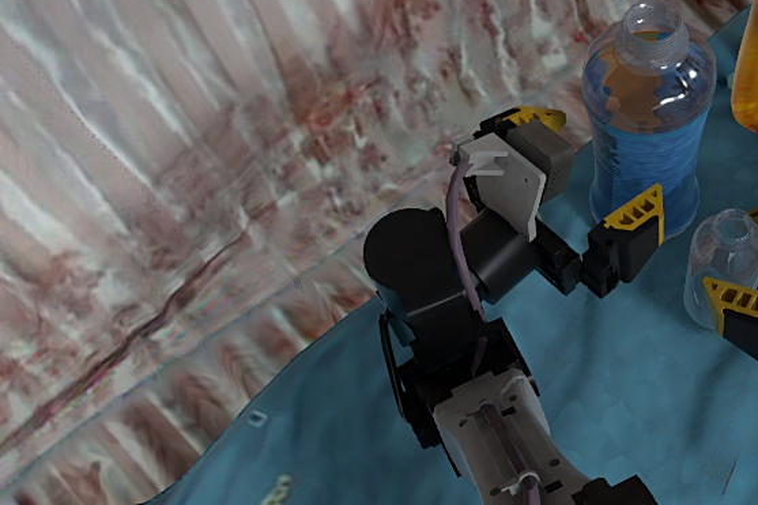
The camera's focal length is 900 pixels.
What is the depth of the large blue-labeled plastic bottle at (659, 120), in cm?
63.3
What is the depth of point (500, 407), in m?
0.51
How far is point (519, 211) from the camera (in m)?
0.59
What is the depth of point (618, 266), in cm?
63.1
